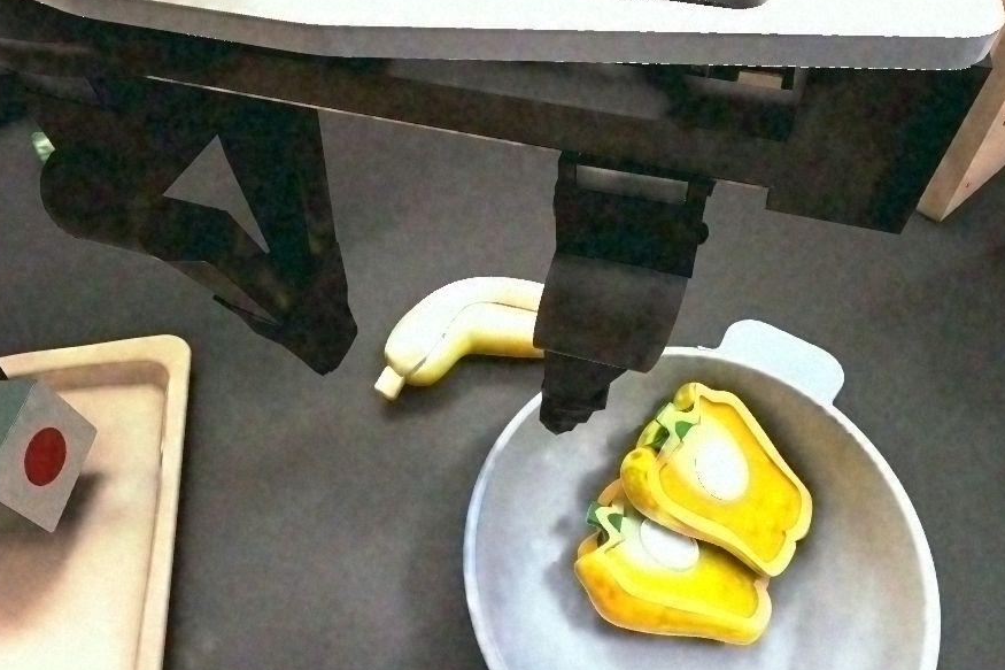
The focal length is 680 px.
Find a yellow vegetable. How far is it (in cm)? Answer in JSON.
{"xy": [714, 487], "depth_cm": 21.0}
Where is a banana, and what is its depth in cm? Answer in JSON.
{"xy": [471, 322], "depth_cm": 26.7}
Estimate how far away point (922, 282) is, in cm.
30.8
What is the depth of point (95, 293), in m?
0.317
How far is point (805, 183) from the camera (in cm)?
7.7
